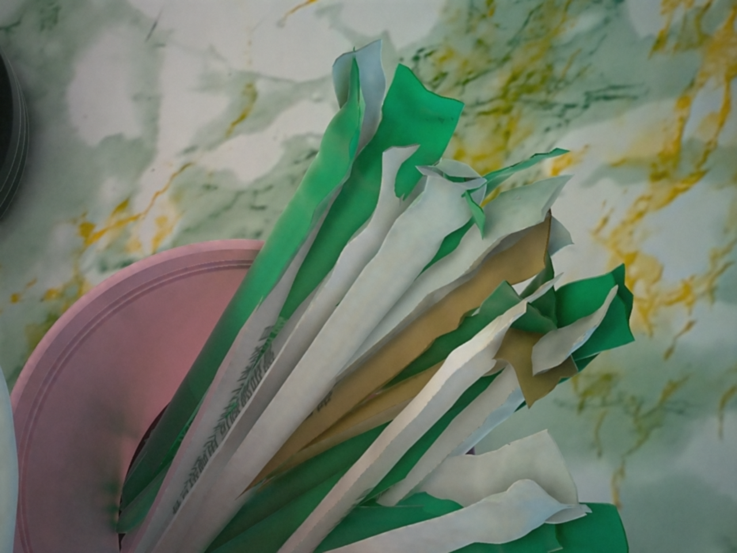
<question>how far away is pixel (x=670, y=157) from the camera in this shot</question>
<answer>55.0 centimeters.</answer>
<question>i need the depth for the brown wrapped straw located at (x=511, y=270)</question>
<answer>34.0 centimeters.</answer>
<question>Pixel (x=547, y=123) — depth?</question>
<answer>55.4 centimeters.</answer>
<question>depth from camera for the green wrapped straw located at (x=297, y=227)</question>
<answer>36.3 centimeters.</answer>
